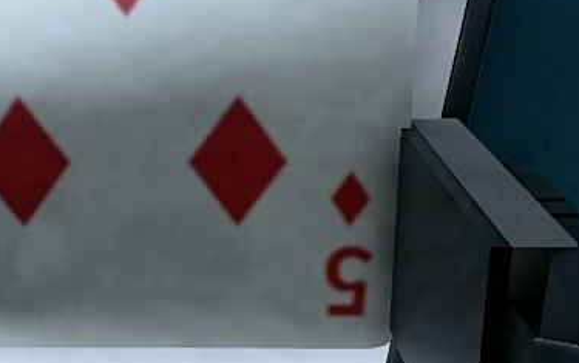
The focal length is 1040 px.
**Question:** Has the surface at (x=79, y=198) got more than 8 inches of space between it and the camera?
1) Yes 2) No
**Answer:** 2

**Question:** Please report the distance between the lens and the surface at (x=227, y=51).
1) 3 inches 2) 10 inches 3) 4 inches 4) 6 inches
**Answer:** 3

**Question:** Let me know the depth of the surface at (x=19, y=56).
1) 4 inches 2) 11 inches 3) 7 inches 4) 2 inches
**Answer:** 1

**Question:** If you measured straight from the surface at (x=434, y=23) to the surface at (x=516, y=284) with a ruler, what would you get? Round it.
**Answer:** 2 inches

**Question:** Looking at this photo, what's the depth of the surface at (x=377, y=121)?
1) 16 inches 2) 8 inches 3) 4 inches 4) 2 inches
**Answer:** 3

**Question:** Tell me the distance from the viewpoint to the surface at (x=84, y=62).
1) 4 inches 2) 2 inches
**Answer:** 1

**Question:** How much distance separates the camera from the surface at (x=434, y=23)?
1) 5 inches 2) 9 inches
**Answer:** 1

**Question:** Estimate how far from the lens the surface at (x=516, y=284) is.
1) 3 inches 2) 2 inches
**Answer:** 1

